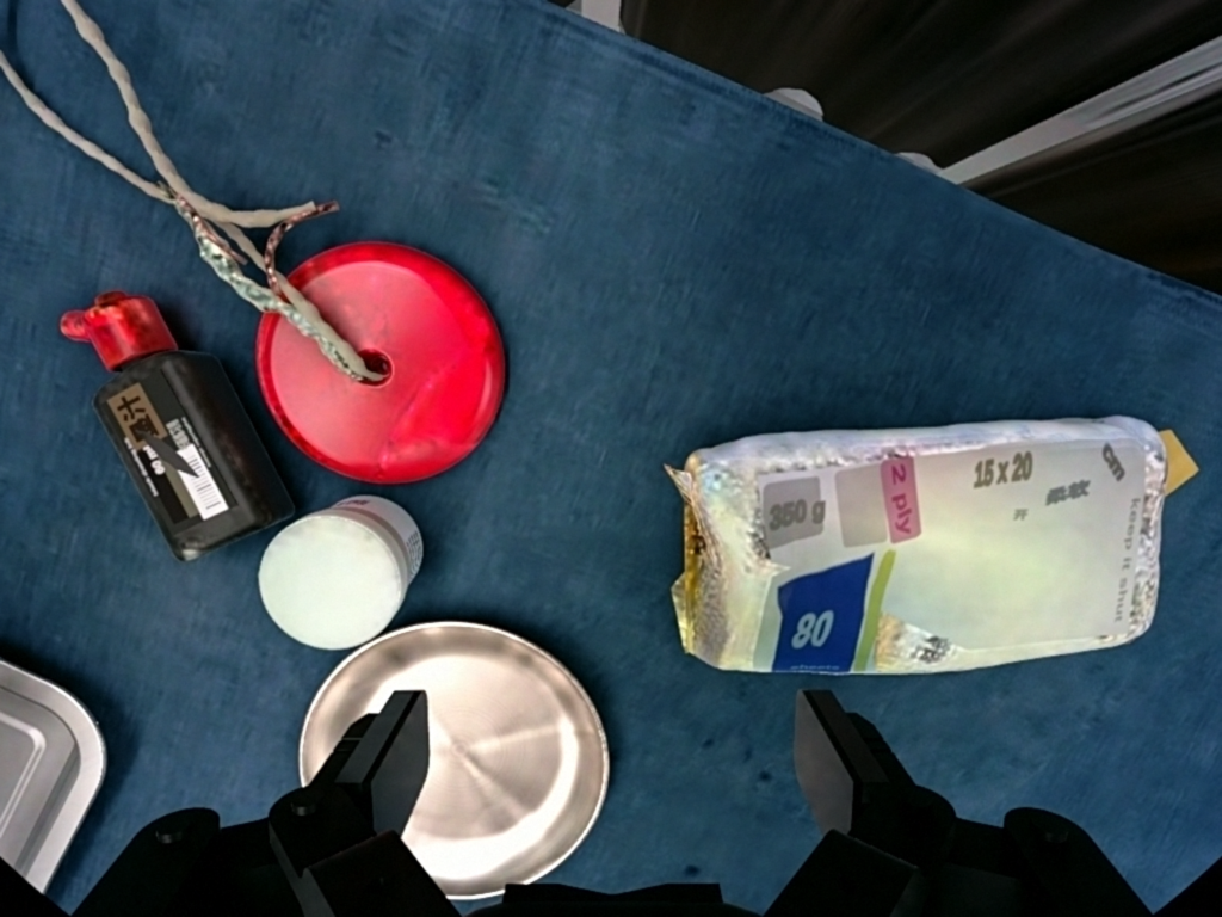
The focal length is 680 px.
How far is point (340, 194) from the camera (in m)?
0.279
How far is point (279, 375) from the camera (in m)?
0.270
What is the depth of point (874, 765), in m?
0.126
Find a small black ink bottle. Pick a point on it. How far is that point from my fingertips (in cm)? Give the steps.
Where the fingertips would meet: at (611, 713), depth ≈ 16.5 cm
Small black ink bottle: at (181, 412), depth ≈ 25.8 cm
Forward = object depth - fingertip depth = 25.8 - 16.5 = 9.3 cm
Right of the fingertips ≈ -16.2 cm
Down from the fingertips ≈ -7.9 cm
Distance = √(forward² + right² + down²) = √(9.3² + (-16.2)² + (-7.9)²) = 20.3 cm
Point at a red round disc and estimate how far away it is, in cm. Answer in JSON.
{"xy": [376, 289], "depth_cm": 26.8}
